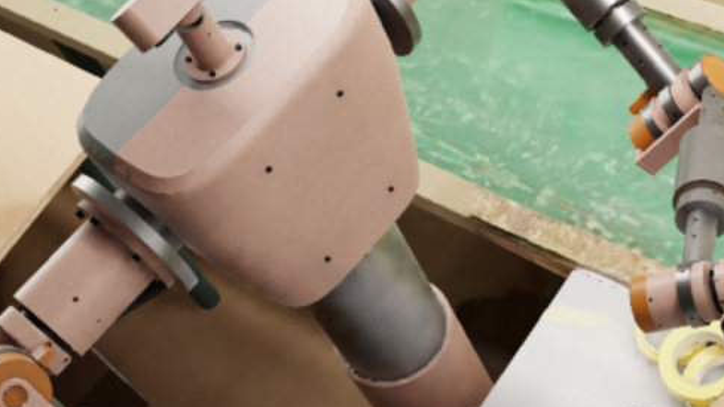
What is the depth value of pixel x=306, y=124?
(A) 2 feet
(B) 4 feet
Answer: (B) 4 feet
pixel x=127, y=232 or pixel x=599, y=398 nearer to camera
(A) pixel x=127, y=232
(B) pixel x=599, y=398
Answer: (A) pixel x=127, y=232
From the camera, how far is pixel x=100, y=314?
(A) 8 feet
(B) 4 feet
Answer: (B) 4 feet
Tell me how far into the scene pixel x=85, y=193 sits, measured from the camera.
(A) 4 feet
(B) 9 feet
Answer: (A) 4 feet
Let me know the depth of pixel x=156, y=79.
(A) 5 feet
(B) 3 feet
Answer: (A) 5 feet
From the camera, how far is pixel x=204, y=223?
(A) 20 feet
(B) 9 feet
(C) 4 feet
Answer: (C) 4 feet
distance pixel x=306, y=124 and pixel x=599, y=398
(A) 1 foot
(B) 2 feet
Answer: (B) 2 feet
